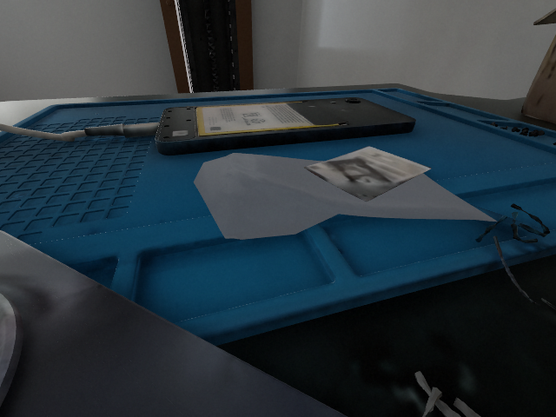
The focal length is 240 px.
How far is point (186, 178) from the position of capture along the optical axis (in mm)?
108

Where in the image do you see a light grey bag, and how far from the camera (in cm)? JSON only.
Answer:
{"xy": [234, 204], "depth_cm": 8.3}

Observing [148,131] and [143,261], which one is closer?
[143,261]

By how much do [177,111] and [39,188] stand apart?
9.9 cm

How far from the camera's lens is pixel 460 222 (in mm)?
89

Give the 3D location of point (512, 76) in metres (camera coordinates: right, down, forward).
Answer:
(0.735, -0.416, 0.779)

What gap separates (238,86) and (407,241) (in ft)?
2.367

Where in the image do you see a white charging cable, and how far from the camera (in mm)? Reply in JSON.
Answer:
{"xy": [64, 137], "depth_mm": 136}

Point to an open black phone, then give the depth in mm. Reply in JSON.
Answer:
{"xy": [188, 130], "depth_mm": 137}

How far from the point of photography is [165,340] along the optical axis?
0.045 metres

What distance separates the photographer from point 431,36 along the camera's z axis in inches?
40.63

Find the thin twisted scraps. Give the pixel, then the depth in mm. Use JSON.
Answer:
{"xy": [446, 409], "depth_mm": 42}

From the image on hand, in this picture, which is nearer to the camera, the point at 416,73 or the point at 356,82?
the point at 416,73

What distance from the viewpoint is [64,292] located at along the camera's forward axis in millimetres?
51

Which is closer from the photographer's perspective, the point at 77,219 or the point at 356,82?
the point at 77,219

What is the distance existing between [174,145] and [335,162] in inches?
3.31

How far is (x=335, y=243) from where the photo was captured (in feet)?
0.255

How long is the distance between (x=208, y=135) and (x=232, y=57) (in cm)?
63.7

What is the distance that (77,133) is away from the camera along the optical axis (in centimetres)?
13.7

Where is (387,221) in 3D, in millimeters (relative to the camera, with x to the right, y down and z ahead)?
(40, 5, 88)

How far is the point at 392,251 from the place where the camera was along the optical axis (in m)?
0.076
